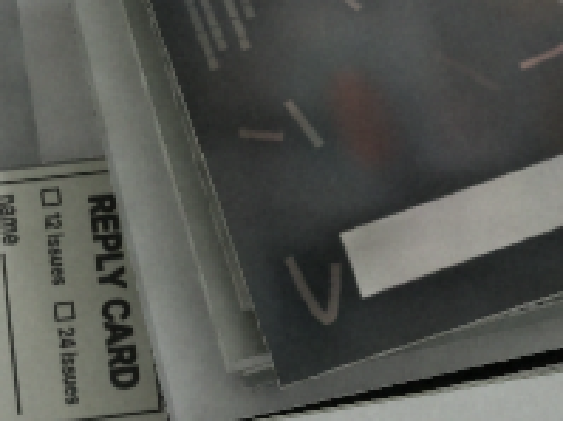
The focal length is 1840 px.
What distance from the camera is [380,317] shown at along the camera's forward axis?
0.544 m

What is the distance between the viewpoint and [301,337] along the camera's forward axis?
54.0 cm

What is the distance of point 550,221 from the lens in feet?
1.837

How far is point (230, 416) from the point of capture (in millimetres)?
571

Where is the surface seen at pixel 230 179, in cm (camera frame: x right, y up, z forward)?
(-1.5, 0.9, 55.5)

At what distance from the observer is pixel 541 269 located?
0.554 meters

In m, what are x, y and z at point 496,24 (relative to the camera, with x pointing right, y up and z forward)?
(0.068, 0.059, 0.583)

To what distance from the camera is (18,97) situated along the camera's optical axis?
682 millimetres

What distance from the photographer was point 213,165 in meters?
0.556

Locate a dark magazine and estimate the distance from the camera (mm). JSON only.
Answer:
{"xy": [425, 89], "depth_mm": 573}

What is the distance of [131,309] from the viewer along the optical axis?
2.117ft
